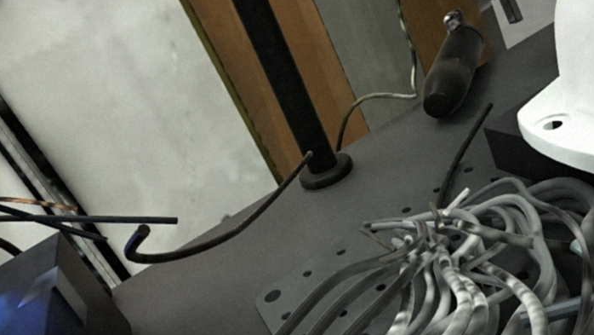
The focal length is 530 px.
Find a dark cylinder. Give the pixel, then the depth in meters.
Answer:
(460,66), 0.477 meters

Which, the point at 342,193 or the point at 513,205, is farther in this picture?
the point at 342,193

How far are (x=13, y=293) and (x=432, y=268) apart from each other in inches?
9.23

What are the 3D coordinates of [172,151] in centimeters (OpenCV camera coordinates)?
(-32.7, -4.2, 137.5)

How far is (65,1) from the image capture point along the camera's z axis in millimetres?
1206

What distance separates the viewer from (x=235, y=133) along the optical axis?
1.45 meters

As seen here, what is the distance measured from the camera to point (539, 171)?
27.1 centimetres

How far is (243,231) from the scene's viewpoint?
45.3 cm

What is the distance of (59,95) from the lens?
122.6 centimetres

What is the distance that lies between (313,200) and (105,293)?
180mm

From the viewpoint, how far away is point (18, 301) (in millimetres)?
279

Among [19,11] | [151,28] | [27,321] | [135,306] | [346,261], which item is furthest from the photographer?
[151,28]

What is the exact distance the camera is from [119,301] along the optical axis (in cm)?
44.0

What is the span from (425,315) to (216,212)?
4.126 ft

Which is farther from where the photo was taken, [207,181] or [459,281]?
[207,181]

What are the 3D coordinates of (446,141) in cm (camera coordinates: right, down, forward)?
(12.2, -2.1, 43.5)

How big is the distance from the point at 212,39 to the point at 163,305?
1234 millimetres

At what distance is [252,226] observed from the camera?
0.45 meters
